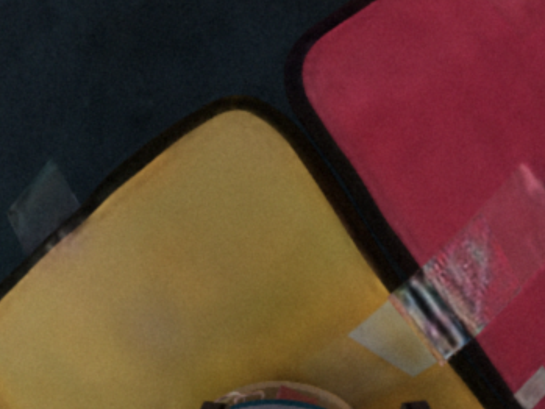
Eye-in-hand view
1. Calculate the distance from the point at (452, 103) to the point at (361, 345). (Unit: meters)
0.128 m.
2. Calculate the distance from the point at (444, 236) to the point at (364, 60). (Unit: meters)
0.094 m.
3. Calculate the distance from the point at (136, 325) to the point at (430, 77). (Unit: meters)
0.196 m.
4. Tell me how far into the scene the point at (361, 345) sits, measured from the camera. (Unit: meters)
0.185 m.
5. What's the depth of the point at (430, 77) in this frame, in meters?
0.172 m.
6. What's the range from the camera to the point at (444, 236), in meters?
0.177 m.
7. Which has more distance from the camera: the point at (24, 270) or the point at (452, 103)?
The point at (24, 270).
